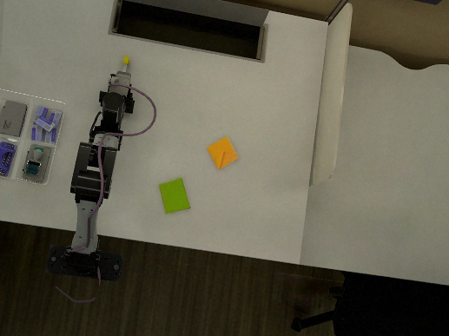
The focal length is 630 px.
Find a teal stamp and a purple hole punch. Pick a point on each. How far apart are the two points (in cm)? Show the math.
Teal stamp: pixel (32, 170), depth: about 179.3 cm
Purple hole punch: pixel (2, 156), depth: about 179.0 cm
Difference in the image plane: about 9.5 cm
Depth difference = 179.3 - 179.0 = 0.3 cm
Straight-line distance = sqrt(difference in the image plane^2 + depth difference^2) = sqrt(9.5^2 + 0.3^2) = 9.5 cm
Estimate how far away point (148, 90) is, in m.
1.932
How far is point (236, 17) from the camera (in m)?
1.997
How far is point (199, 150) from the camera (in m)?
1.925
